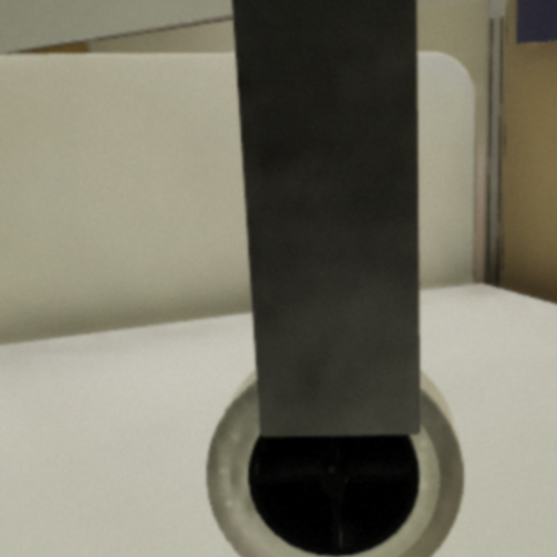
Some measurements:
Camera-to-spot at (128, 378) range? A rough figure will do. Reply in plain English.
Somewhere near 65 cm.

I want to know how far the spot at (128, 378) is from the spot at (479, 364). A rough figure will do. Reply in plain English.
They're about 23 cm apart.

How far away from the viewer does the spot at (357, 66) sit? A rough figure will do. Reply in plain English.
I'd estimate 13 cm.

